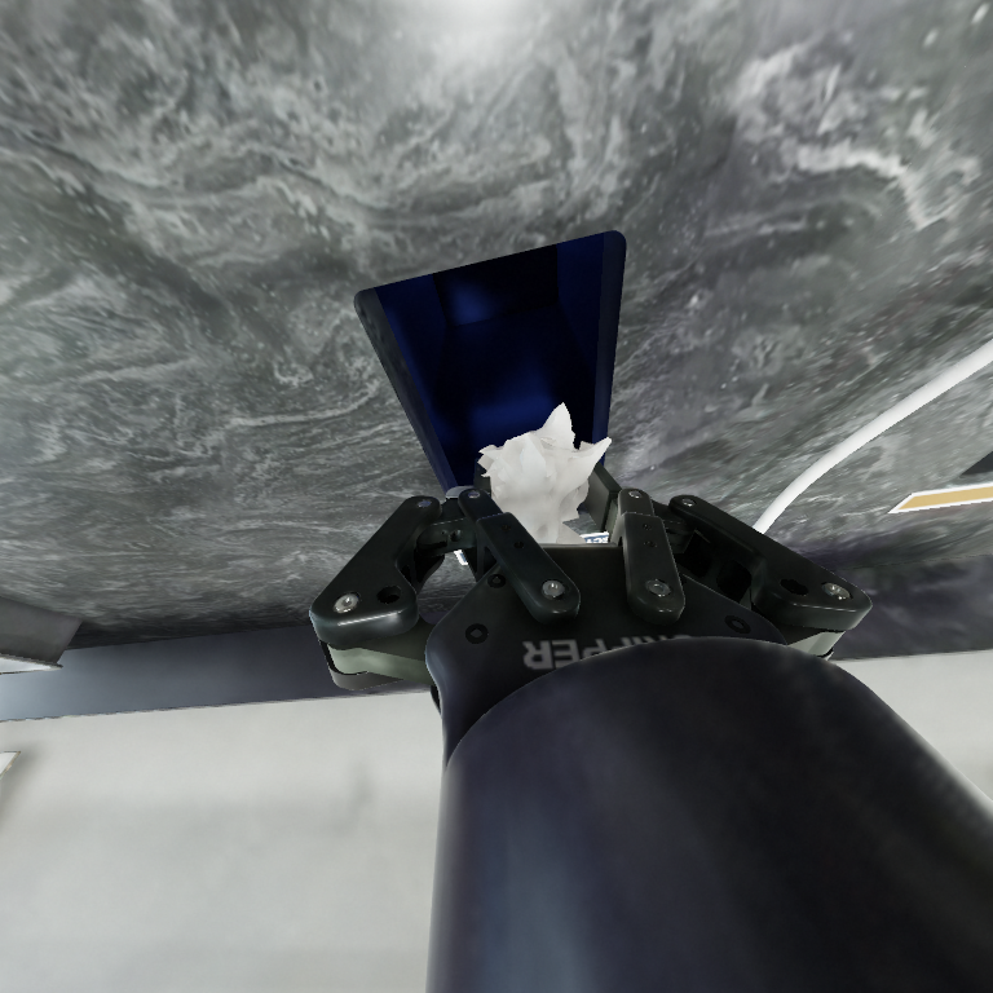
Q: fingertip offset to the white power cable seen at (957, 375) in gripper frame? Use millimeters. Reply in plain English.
225 mm to the right, 46 mm up and 10 mm forward, relative to the hand.
